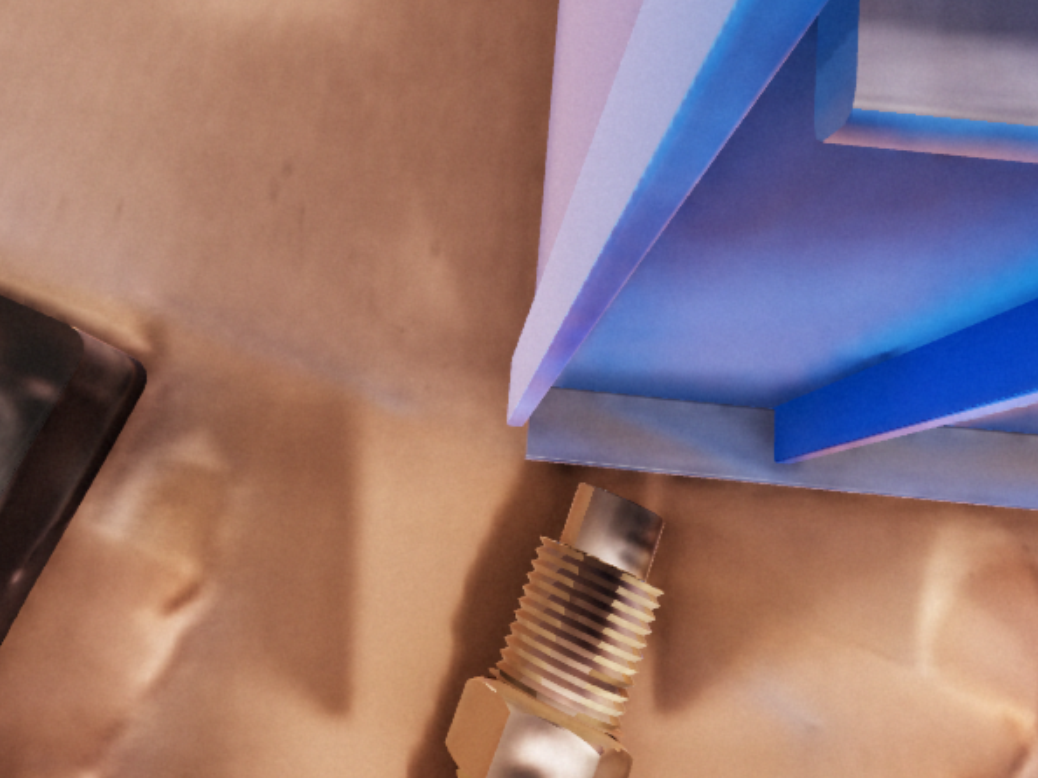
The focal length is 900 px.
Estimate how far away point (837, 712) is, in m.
0.13
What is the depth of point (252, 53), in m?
0.16
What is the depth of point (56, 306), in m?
0.15
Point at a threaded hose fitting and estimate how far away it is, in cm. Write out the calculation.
Position in the image: (532, 731)
Opposite edges: (456, 710), (632, 763)
Apparent span = √((632 - 456)² + (763 - 710)²) = 184 px
Physical span ≈ 2.4 cm
Distance = focal length × physical span / apparent span = 900 × 2.4 / 184 = 11.7 cm
